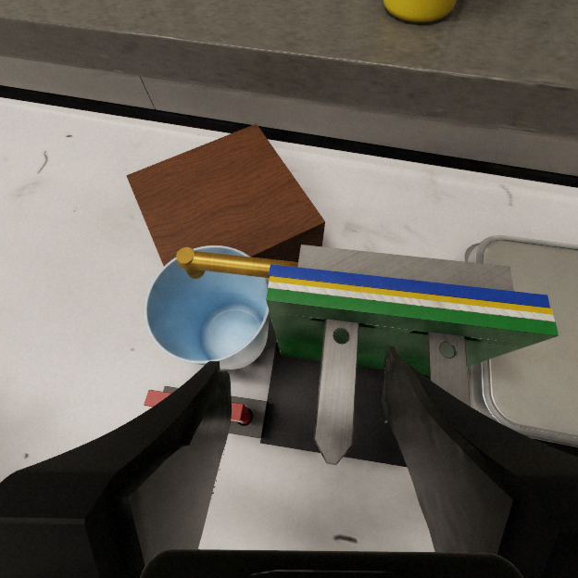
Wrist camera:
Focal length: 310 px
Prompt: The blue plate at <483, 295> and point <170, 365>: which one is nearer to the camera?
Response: The blue plate at <483, 295>.

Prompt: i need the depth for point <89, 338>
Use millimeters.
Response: 263 mm.

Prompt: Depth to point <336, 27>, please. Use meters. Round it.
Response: 0.27 m.

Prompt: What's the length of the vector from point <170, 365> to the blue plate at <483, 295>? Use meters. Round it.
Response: 0.22 m.

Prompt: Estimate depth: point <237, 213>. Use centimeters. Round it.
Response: 26 cm.

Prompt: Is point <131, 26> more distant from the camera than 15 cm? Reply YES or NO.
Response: YES.

